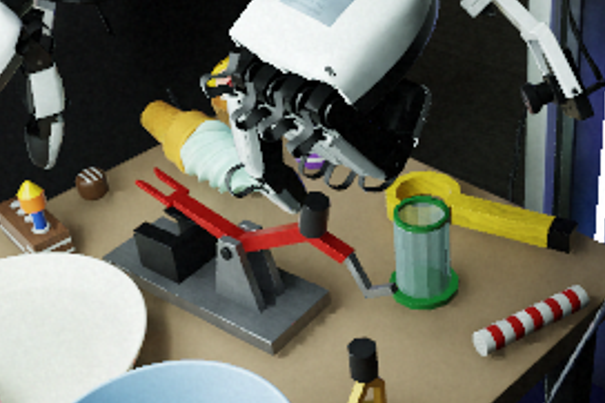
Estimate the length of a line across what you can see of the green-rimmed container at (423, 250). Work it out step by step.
Actual span ≈ 8.0 cm
Edge pixels: (423, 195), (423, 309)
Apparent span = 309 - 195 = 114 px
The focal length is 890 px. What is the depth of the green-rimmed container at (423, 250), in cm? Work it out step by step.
Depth = focal length · actual span / apparent span = 890 · 8.0 / 114 = 62.5 cm
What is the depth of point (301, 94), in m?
0.430
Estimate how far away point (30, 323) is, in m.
0.648
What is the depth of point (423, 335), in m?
0.614
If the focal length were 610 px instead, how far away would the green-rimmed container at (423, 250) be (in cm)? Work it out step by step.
Depth = focal length · actual span / apparent span = 610 · 8.0 / 114 = 42.8 cm
